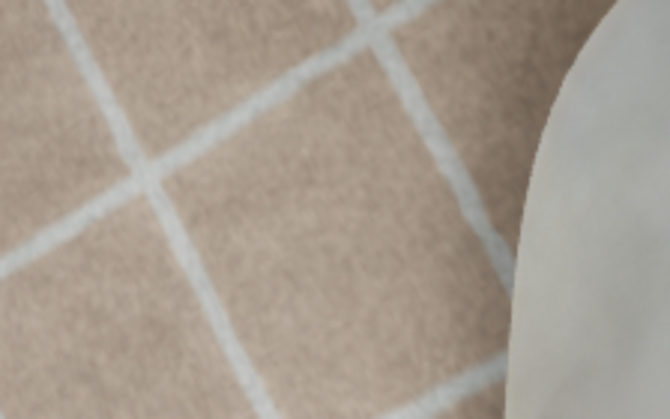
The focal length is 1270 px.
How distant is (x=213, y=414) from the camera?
0.178m

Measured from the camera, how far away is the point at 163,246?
183 mm

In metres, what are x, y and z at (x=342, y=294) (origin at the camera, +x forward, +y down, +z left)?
(0.174, 0.012, -0.001)

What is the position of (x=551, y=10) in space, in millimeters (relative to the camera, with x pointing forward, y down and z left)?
(167, -25, -28)

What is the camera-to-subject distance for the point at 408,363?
171 millimetres

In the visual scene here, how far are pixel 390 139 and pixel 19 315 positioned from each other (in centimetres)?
6.2

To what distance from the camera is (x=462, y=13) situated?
17.1cm

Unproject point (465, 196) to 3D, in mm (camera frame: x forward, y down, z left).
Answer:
(170, -2, -17)

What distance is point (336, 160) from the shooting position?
175mm

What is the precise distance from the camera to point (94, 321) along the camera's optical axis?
185 mm

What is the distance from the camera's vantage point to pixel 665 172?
113 mm

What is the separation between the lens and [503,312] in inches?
6.60

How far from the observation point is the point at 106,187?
0.185 meters
